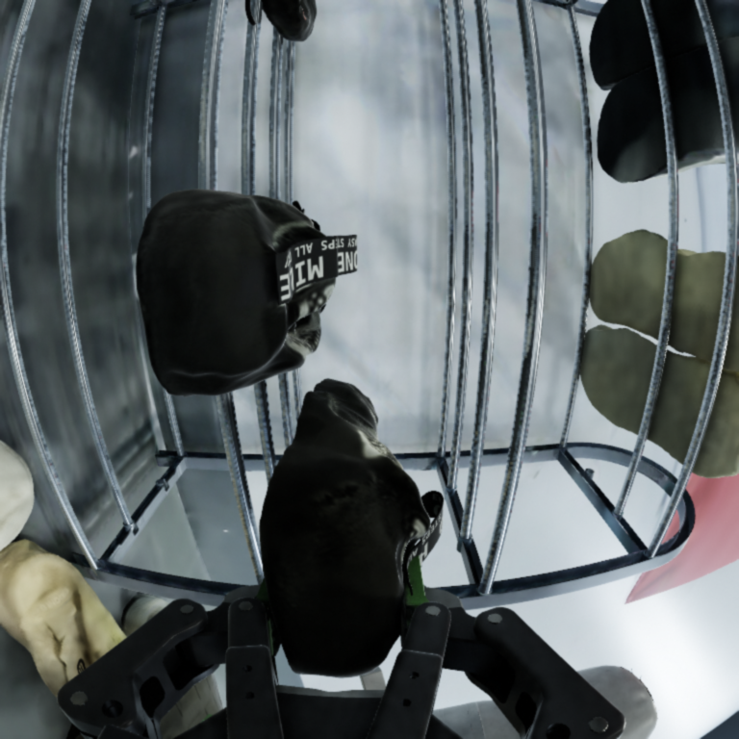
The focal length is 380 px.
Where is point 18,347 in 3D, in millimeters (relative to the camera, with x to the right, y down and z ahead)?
(-231, -14, 179)

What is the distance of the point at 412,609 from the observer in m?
0.107

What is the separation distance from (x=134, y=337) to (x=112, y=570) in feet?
0.850

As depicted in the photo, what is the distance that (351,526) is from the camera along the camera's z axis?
0.377 feet

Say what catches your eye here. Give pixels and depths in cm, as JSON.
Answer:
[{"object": "metal shoe rack", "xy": [558, 583], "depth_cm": 23.8}]

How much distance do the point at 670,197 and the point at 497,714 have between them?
403 millimetres

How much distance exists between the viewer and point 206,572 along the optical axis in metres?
0.534

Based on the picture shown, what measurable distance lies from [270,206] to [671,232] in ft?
0.952

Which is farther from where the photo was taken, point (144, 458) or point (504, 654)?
point (144, 458)

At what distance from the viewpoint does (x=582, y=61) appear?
286mm

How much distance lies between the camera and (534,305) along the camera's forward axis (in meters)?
0.174

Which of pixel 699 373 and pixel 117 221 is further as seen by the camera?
pixel 117 221

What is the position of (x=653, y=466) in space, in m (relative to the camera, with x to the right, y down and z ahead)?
(0.352, 0.120, 0.375)

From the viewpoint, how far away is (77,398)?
286 millimetres

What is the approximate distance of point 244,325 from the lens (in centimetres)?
11.8

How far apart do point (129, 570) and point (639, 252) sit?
1.705ft

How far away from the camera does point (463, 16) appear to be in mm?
228

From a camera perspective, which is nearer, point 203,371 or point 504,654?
point 504,654
